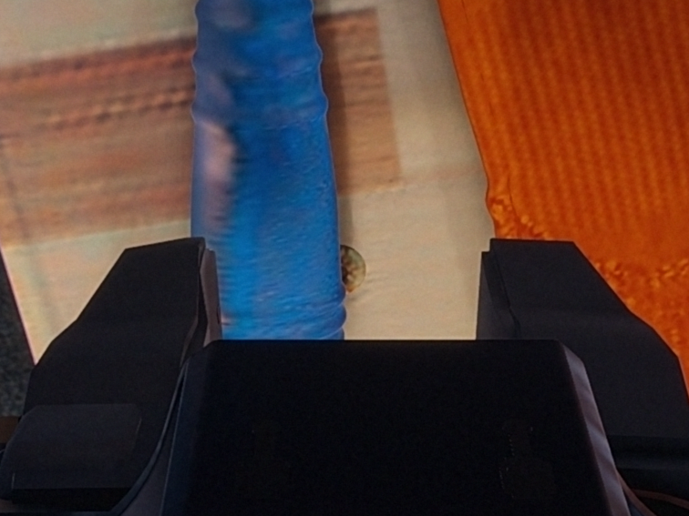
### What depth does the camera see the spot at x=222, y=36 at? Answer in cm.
19.0 cm.

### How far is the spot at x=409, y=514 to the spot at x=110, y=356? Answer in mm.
64 mm.

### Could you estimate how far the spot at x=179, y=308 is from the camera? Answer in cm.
15.0 cm.

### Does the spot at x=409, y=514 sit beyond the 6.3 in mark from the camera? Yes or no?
No.

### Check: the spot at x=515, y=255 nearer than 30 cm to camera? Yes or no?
Yes.

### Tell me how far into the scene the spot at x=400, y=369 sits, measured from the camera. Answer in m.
0.095 m.

